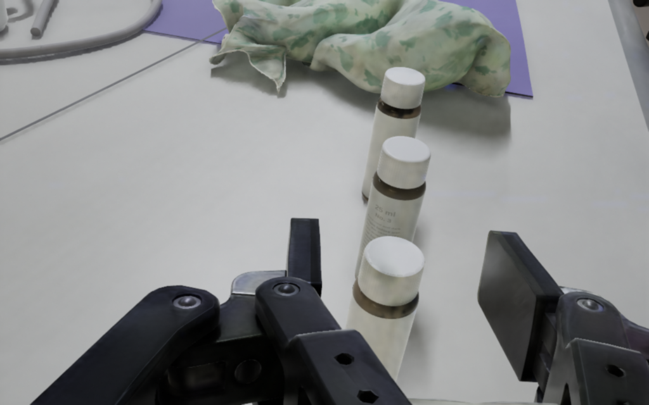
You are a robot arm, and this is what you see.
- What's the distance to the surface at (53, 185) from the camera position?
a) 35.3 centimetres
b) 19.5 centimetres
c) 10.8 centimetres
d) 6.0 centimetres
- a
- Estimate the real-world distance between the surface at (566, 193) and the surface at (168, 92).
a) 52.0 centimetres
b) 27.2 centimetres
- b
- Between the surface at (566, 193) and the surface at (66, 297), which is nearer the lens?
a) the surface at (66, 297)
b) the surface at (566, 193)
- a
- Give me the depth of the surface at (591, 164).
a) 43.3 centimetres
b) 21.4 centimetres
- a
